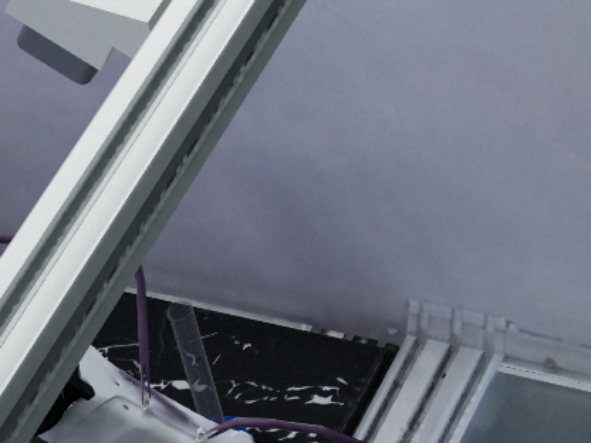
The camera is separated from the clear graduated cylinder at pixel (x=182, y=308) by 2.5 m.
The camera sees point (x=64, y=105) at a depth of 2.6 m.
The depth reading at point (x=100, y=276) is 1.4 m.
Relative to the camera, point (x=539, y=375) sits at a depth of 2.6 m.
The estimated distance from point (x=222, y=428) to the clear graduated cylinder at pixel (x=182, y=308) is 0.2 m.
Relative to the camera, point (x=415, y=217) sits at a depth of 2.5 m.
